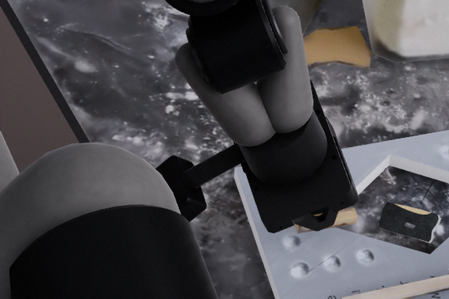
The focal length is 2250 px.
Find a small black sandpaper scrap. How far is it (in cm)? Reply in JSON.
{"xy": [400, 217], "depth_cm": 168.2}
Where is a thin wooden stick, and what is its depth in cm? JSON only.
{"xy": [421, 290], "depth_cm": 162.1}
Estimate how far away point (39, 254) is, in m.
0.963
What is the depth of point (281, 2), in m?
1.807
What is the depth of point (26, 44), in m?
1.777
